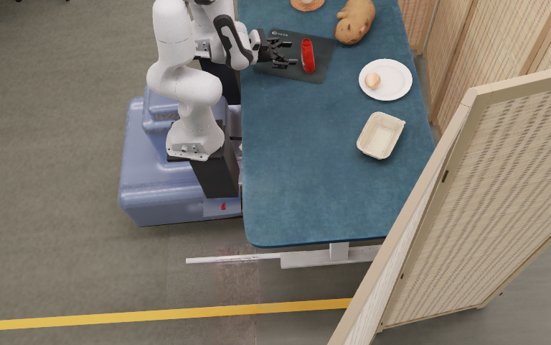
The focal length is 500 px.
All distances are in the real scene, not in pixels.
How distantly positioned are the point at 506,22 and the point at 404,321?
49.83 inches

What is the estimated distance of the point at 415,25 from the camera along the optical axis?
276.8cm

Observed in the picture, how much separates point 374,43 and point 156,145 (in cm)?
101.9

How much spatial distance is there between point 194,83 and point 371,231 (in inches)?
29.68

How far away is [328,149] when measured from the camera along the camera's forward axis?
1839mm

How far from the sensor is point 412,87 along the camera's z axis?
1.939 metres

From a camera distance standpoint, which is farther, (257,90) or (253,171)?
(257,90)

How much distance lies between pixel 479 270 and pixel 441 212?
666mm

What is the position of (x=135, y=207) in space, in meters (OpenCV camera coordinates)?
(-0.631, 0.157, 2.239)

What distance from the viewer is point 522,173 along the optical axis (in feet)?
3.394

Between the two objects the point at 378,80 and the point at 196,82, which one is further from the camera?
the point at 378,80

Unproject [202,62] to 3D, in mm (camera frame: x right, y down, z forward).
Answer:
(-315, -476, 2152)

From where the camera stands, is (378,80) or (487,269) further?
(378,80)

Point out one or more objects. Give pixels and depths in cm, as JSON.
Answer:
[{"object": "white plate", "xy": [388, 72], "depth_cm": 197.6}, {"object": "red ketchup bottle", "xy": [310, 62], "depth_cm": 195.9}, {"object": "brown capybara plush", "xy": [354, 24], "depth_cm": 199.2}, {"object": "beige rectangular food box", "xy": [378, 129], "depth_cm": 185.4}]

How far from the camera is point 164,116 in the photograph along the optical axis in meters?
2.004

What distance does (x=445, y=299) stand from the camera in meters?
1.944

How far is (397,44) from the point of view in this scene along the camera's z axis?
6.723 feet

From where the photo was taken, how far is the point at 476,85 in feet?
6.796
